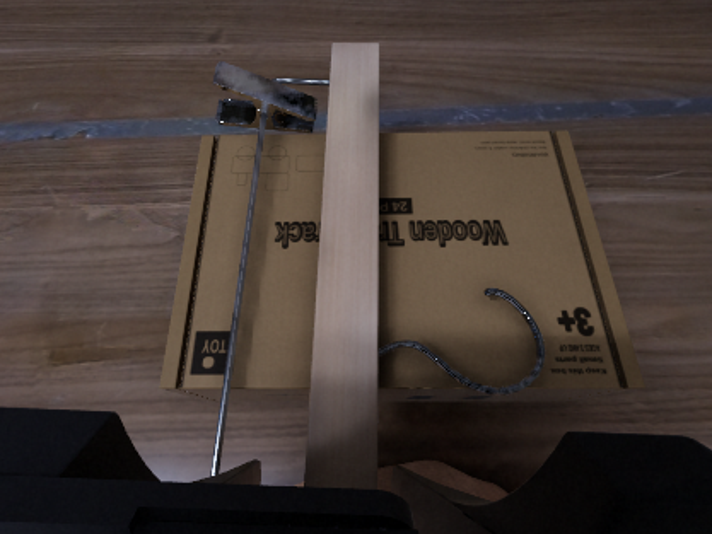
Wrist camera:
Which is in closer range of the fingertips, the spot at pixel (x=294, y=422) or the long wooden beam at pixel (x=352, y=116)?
the spot at pixel (x=294, y=422)
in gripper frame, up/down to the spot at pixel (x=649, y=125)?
up: 132 mm
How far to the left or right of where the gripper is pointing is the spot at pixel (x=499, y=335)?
right: 78 mm
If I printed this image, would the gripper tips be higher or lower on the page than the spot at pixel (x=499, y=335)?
lower
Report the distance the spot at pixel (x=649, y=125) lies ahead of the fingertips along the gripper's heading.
214 mm
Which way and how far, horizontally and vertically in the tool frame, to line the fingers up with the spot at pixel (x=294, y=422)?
left: 20 mm / down: 25 mm
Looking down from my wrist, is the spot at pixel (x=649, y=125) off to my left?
no
